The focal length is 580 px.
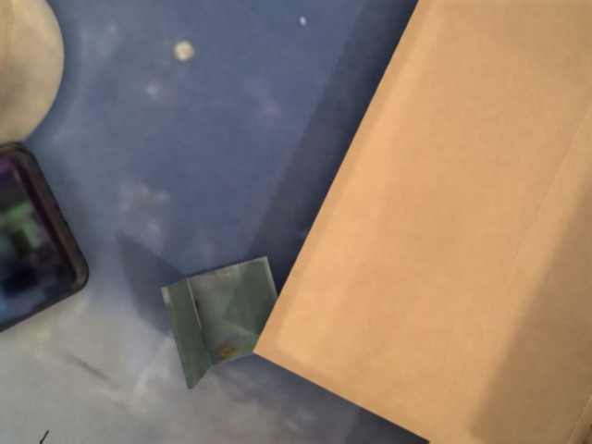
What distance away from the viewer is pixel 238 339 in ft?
0.952

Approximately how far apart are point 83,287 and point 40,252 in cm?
2.7

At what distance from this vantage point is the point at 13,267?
0.287m

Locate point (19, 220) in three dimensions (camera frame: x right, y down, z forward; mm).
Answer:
(-135, -1, 287)

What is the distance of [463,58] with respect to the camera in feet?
0.857

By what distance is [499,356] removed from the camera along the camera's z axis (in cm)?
25.6

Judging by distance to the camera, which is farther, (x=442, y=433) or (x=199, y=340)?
(x=199, y=340)

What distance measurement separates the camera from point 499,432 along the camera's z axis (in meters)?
0.255

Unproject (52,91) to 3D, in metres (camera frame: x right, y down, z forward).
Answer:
(-0.121, -0.065, 0.291)

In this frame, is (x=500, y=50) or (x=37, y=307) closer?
(x=500, y=50)

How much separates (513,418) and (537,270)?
0.065 metres

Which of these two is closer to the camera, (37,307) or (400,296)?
(400,296)

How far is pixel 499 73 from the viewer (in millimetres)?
260

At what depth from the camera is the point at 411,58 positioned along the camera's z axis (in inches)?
10.38

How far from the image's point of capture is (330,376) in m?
0.263

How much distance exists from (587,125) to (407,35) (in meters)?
0.088

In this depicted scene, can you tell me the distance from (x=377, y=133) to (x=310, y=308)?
8.5 cm
